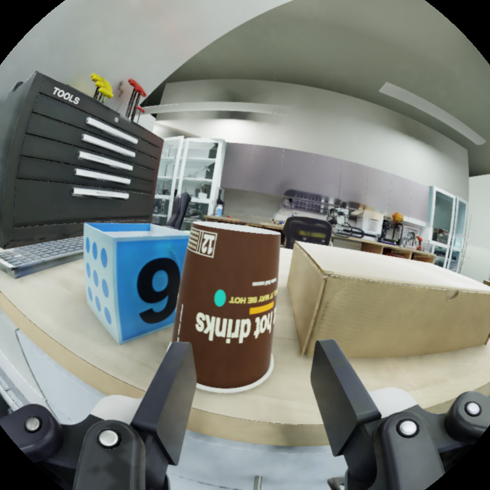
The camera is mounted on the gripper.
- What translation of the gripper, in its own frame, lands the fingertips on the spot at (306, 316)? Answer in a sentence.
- The hand-frame displacement from the fingertips to the spot at (306, 316) is 0.054 m right, 0.039 m down and 0.110 m forward.
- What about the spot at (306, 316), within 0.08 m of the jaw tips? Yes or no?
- no
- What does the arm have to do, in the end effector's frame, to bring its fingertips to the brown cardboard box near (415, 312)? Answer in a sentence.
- Using the gripper's own axes, the move from the fingertips to the brown cardboard box near (415, 312) is 0.160 m right, 0.032 m down and 0.076 m forward.
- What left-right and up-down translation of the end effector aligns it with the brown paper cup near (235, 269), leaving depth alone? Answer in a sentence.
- The end effector points straight at the brown paper cup near (235, 269) after shifting 0.009 m left and 0.023 m up.
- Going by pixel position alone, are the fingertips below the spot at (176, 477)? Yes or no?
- No.
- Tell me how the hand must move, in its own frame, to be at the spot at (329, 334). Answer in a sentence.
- In the end effector's frame, the offset from the fingertips to the spot at (329, 334) is 0.071 m right, 0.047 m down and 0.089 m forward.
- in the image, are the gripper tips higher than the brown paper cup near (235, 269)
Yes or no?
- No.
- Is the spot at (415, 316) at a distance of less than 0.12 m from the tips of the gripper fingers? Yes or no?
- no
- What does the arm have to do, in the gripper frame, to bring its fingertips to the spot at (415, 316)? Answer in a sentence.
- The TCP reaches the spot at (415, 316) after a tool-frame translation of 0.163 m right, 0.036 m down and 0.076 m forward.
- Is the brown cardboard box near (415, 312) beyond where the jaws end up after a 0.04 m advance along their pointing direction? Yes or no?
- yes
